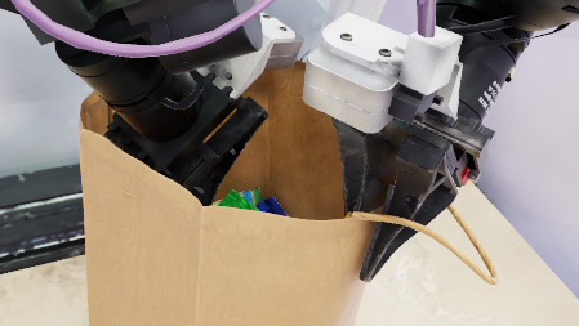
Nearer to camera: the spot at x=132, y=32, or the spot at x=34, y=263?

the spot at x=132, y=32

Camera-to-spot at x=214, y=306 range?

roughly 16.4 inches

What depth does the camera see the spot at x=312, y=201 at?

roughly 24.6 inches

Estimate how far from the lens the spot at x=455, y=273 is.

roughly 32.9 inches

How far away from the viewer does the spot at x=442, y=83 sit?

roughly 11.3 inches

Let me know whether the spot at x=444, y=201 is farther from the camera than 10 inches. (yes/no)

yes

